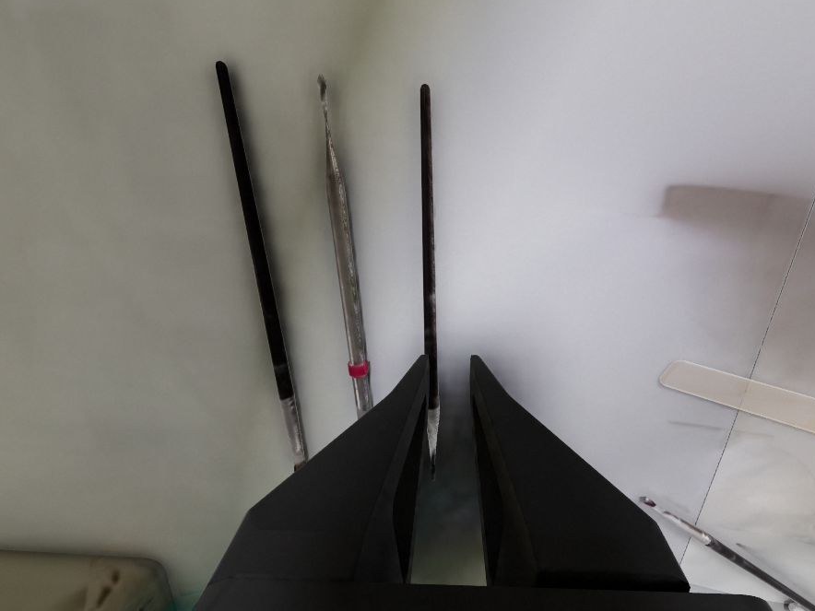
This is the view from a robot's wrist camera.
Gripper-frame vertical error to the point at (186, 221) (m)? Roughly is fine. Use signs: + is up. 0.05
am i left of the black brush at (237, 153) No
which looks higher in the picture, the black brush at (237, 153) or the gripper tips The black brush at (237, 153)
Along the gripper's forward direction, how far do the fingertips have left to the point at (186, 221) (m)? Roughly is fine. 0.02
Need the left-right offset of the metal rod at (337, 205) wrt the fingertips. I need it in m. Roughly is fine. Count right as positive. -0.04
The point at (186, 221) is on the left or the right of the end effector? left
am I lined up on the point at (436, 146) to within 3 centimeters No
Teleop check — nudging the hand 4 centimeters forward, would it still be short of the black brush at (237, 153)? No
